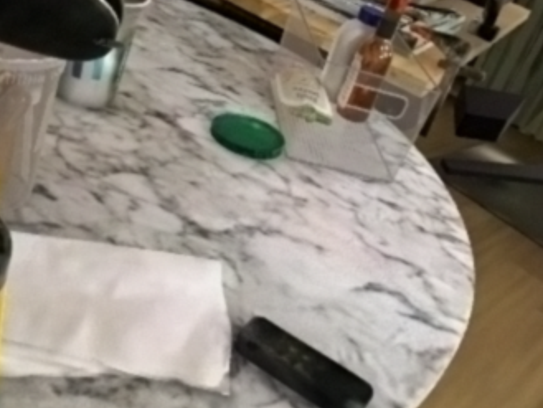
camera to the white paper near (141, 327) distance pls
(Unit: inches)
Answer:
19 inches
camera to the spot at pixel (195, 17) distance pls
(Unit: inches)
Answer:
45 inches
camera to the clear plastic bin near (316, 121) distance pls
(Unit: inches)
Answer:
31 inches
camera to the spot at pixel (383, 270) distance pls
(Unit: inches)
Answer:
26 inches
camera to the spot at pixel (520, 332) distance pls
(Unit: inches)
Answer:
81 inches
camera to the black oblong box near (309, 372) distance pls
(Unit: inches)
Answer:
19 inches
How far back from the lens is the spot at pixel (352, 270)? (Unit: inches)
Answer:
26 inches
